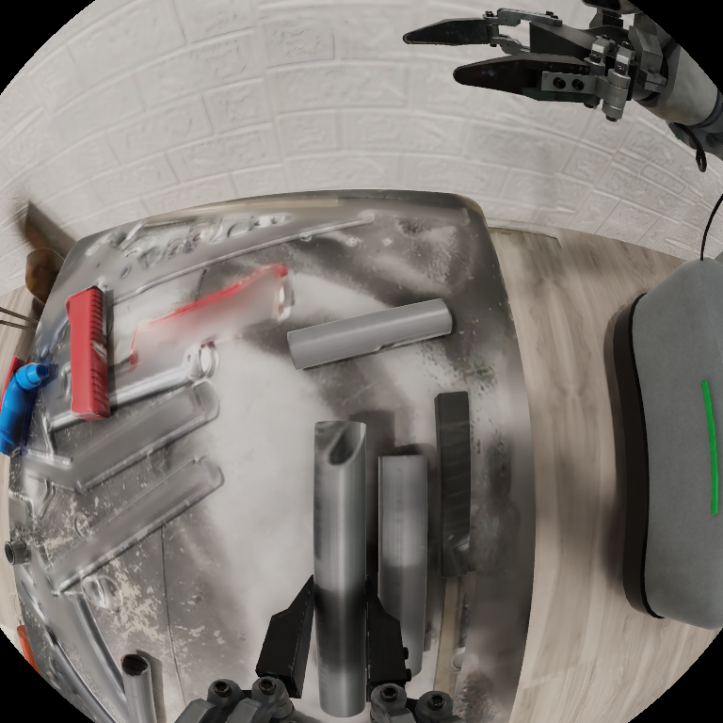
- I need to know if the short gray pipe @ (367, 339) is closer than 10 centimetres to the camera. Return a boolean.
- false
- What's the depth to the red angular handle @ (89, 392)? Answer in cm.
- Looks like 15.3 centimetres.
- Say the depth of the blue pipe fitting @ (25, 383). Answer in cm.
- Approximately 15.4 centimetres.
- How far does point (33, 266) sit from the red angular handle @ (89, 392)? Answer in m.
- ~0.699 metres
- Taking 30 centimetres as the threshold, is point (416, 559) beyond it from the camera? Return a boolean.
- false
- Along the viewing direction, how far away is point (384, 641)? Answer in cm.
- The camera is 7.2 centimetres from point (384, 641).
